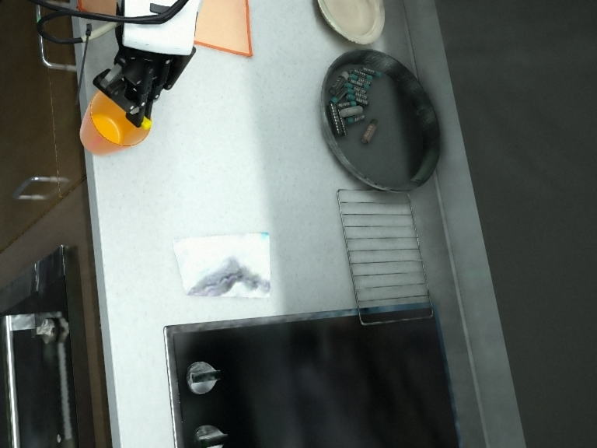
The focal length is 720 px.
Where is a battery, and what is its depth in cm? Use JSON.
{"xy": [336, 128], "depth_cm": 115.9}
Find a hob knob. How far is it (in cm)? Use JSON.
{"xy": [199, 377], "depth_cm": 89.4}
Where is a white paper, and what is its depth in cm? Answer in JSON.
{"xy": [228, 271], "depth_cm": 99.1}
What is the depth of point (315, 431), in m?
1.006
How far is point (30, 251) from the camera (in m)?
1.213
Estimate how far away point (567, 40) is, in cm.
40.7
